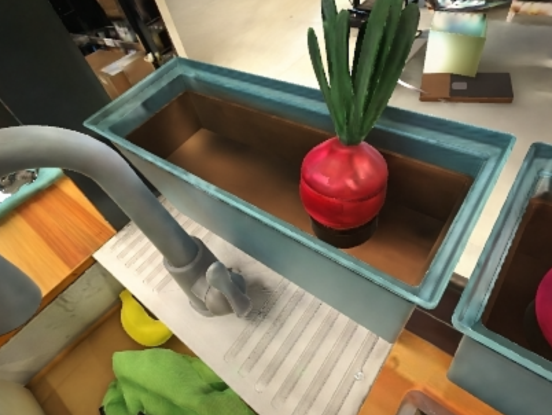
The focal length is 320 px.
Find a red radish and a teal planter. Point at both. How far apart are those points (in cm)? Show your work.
Red radish: pixel (339, 195), depth ≈ 16.2 cm
Teal planter: pixel (191, 129), depth ≈ 30.3 cm
Gap in the image plane ≈ 13.4 cm
Depth gap = 30.3 - 16.2 = 14.1 cm
Straight-line distance = sqrt(gap in the image plane^2 + depth gap^2) = sqrt(13.4^2 + 14.1^2) = 19.5 cm
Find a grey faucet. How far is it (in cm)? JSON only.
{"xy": [7, 307], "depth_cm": 17.5}
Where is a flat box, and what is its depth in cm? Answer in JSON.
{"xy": [503, 94], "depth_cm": 125.6}
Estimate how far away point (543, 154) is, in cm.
14.4
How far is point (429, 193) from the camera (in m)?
0.190
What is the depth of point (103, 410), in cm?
33.3
